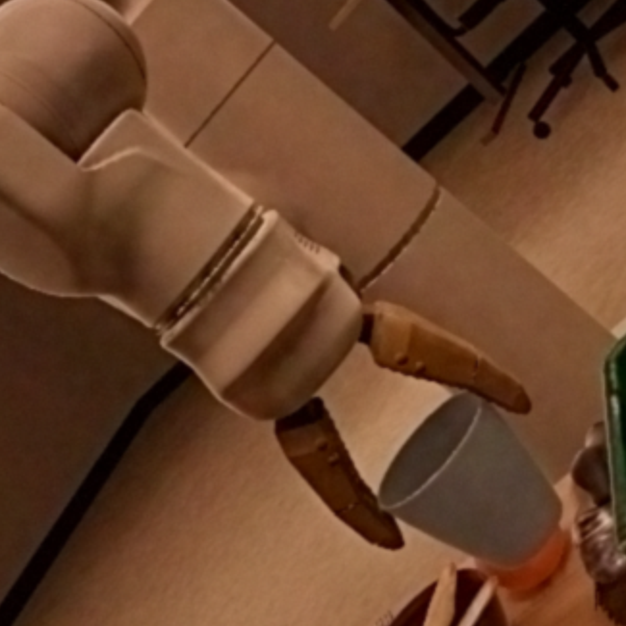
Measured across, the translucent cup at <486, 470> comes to 7.1 cm.
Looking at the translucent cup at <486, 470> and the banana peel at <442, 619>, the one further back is the banana peel.
